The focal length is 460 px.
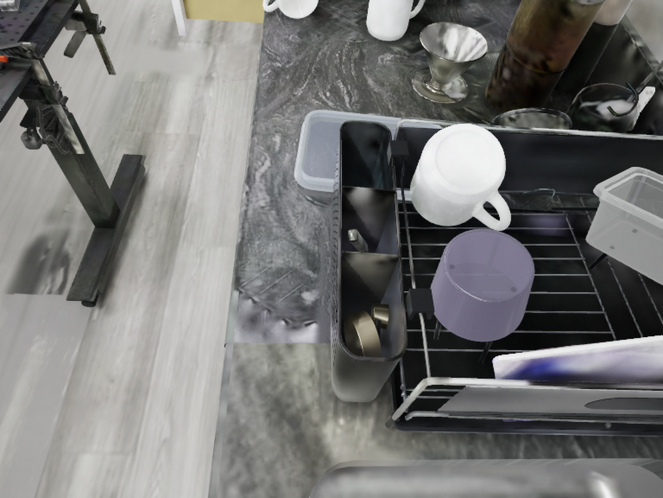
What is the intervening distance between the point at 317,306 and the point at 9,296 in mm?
1359

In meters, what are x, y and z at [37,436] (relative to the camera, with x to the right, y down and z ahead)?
(-0.793, 0.504, 1.229)

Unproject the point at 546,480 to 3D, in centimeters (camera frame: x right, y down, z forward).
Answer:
(27.0, 29.1, 57.4)

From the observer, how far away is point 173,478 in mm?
1197

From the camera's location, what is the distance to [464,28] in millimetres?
746

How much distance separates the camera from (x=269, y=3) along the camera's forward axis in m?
0.89

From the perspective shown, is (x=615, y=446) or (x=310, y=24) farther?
(x=310, y=24)

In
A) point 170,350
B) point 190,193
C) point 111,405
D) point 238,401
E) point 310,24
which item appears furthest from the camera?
point 190,193

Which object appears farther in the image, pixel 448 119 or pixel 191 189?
pixel 191 189

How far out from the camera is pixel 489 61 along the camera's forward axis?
0.83 m

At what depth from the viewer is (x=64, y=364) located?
1340mm

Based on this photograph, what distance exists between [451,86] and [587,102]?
211 mm

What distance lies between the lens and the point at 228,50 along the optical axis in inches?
88.31

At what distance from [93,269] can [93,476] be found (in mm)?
595

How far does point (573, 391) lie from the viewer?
344mm

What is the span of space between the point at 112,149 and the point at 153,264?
59.9 centimetres

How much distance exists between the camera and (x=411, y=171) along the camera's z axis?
0.54 meters
